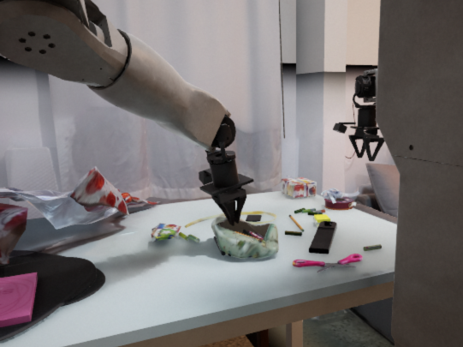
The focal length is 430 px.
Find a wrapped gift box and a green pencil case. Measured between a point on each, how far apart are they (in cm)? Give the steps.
Wrapped gift box: at (299, 185), depth: about 145.7 cm
Green pencil case: at (239, 248), depth: about 90.3 cm
Gap across the image: about 21.8 cm
Depth gap = 145.7 - 90.3 = 55.4 cm
Distance = sqrt(gap across the image^2 + depth gap^2) = sqrt(21.8^2 + 55.4^2) = 59.5 cm
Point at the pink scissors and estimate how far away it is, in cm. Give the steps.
Position in the image: (357, 256)
Opposite edges: (295, 267), (361, 260)
Size in pixels = sqrt((361 - 295)^2 + (267 - 260)^2) = 66 px
Actual size: about 14.4 cm
Distance = focal length * actual size / size in pixels = 430 * 14.4 / 66 = 93.8 cm
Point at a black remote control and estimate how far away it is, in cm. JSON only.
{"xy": [324, 236], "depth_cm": 102.3}
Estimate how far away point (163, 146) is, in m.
1.698
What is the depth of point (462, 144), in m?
0.523
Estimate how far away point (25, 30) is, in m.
0.475
